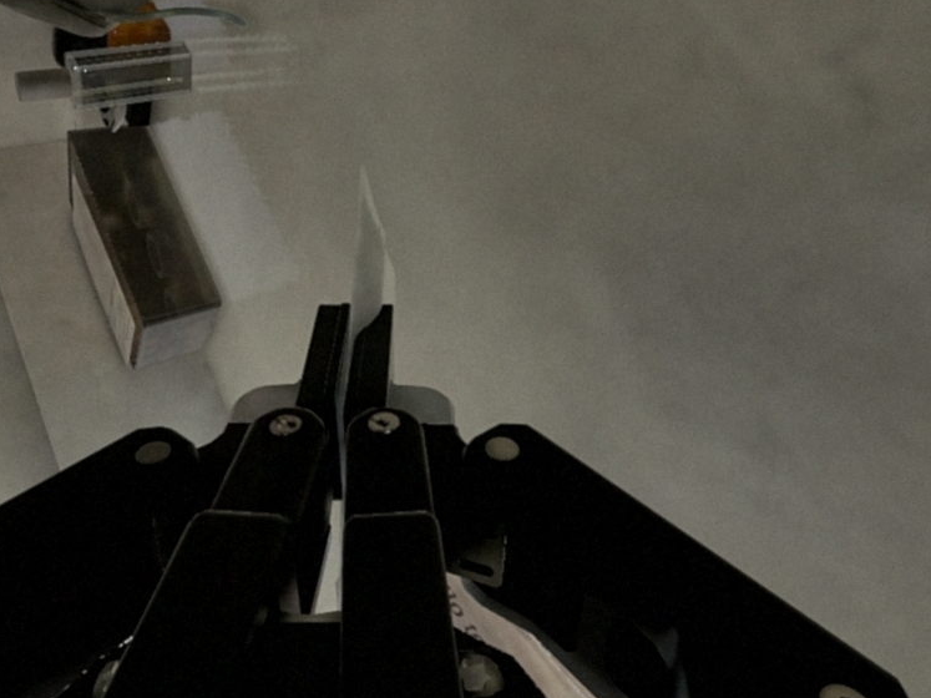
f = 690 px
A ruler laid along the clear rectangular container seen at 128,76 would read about 8.4 cm.
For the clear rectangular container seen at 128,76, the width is 3.9 cm.
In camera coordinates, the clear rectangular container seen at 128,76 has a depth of 49.7 cm.
